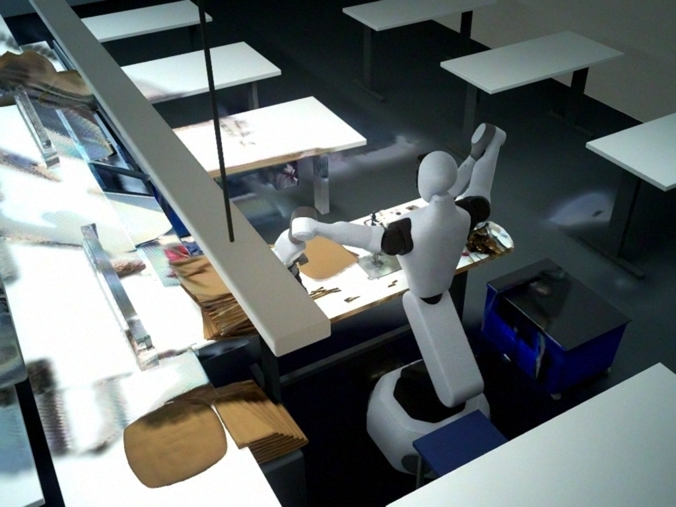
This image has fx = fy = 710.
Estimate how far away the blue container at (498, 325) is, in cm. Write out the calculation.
Real span: about 68.4 cm
Edges: (481, 330), (610, 366)
Span in pixels = sqrt((610 - 481)^2 + (366 - 330)^2) = 134 px
Distance from the camera = focal length * real span / span in pixels = 710 * 68.4 / 134 = 362.4 cm
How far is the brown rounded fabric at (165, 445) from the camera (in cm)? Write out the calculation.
Real span: about 34.4 cm
Edges: (128, 465), (219, 419)
Span in pixels = sqrt((219 - 128)^2 + (465 - 419)^2) = 102 px
Distance from the camera = focal length * real span / span in pixels = 710 * 34.4 / 102 = 239.5 cm
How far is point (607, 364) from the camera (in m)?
3.676
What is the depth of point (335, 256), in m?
3.409
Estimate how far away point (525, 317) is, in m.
3.558
